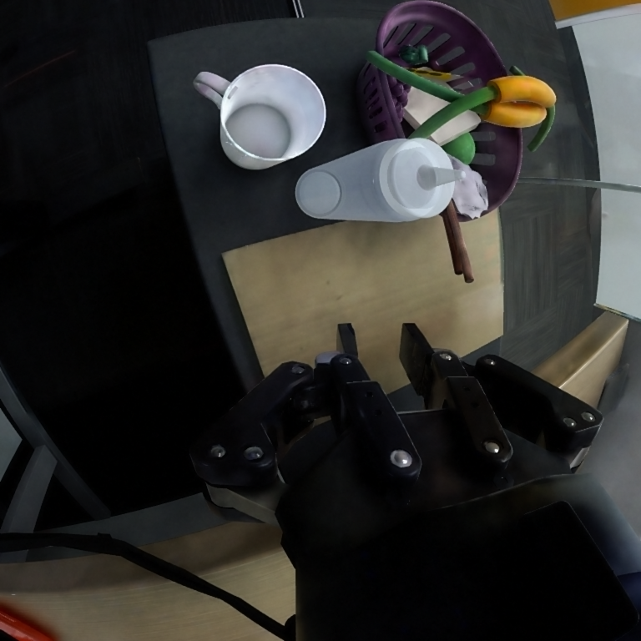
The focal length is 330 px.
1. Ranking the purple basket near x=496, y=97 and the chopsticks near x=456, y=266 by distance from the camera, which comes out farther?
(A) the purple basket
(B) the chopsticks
B
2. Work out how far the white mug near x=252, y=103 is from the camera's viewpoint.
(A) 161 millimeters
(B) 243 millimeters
B
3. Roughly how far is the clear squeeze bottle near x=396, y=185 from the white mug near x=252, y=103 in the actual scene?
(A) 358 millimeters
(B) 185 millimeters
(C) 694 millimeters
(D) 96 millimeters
B
